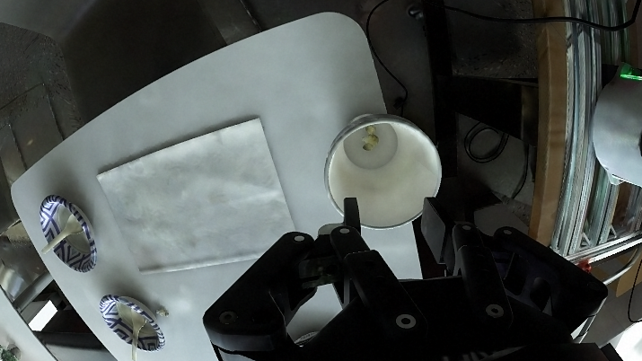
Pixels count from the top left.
claw alignment to the long cord at [522, 21] - right by 22.8 cm, then up by 17.3 cm
fingers to the long cord at [522, 21] forward along the gripper's axis - 22.8 cm
offset to the spot at [162, 93], gripper frame - left by 24.5 cm, then up by 6.8 cm, then forward by 18.8 cm
required lateral move for the white napkin at [185, 206] - left
side offset from the gripper to the spot at [176, 169] - left by 23.8 cm
